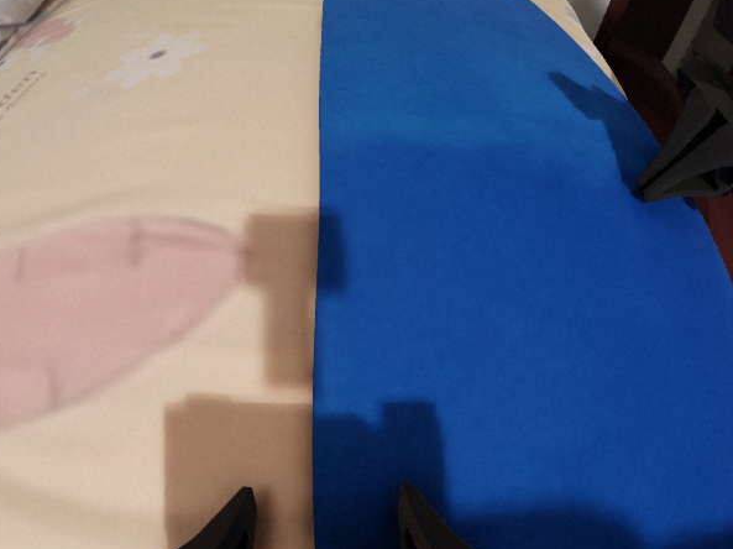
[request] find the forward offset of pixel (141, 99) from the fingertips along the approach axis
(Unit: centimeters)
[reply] approximately 18.5 centimeters
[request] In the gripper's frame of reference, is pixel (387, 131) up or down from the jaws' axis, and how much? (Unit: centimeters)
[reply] up by 12.3 centimeters
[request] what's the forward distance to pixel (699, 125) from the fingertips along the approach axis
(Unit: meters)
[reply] approximately 0.063 meters
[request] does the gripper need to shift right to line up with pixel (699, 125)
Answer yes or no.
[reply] yes
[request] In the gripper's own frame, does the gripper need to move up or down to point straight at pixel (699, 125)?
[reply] up
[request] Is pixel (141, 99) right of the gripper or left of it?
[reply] left
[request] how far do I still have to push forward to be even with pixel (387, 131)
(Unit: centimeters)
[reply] approximately 13.0 centimeters
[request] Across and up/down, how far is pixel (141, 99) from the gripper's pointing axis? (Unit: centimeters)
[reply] left by 15.2 centimeters / up by 16.6 centimeters
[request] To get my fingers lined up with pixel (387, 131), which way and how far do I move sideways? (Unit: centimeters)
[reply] right by 3.2 centimeters
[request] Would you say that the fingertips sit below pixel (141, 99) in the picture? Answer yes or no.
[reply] yes
